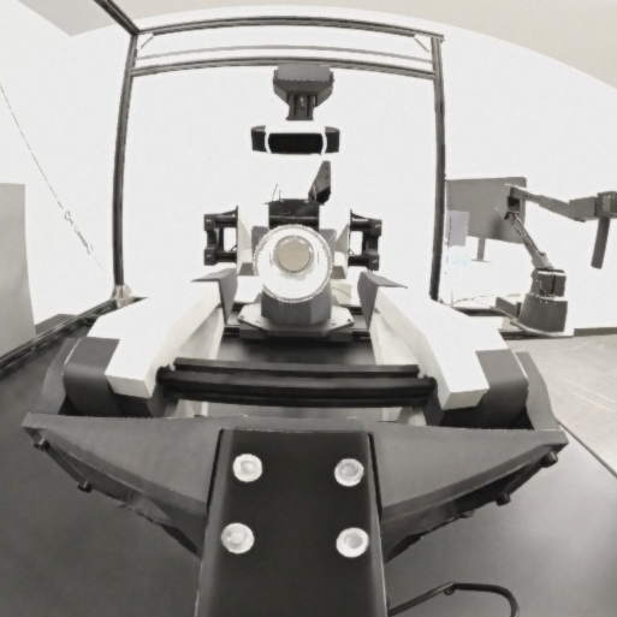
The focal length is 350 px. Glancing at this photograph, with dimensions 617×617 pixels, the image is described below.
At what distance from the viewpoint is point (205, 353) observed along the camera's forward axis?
129 mm

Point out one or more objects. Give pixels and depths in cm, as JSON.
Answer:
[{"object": "clear plastic cup", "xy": [297, 253], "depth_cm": 22.2}]

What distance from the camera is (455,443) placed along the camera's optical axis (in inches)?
2.56

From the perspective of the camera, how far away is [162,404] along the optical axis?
0.092m

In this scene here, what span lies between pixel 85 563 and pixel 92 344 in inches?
7.61

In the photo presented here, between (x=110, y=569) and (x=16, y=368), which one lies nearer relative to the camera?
(x=110, y=569)

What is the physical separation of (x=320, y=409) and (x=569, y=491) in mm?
278

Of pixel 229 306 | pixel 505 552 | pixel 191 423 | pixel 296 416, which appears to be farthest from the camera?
pixel 296 416

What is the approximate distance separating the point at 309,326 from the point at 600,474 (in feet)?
1.508

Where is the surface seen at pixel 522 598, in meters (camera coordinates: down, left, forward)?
(0.186, -0.136, 0.136)

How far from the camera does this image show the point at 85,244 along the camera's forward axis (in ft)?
1.895

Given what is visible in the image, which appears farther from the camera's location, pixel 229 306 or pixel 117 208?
pixel 117 208

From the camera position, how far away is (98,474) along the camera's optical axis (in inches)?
2.85

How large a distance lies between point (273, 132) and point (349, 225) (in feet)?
0.389

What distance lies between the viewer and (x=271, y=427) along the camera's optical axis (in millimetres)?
62

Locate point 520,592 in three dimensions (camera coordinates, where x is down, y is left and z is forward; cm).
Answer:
(18.5, -13.7, 14.1)

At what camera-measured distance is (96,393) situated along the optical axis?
0.076 m

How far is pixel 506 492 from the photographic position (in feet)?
0.302
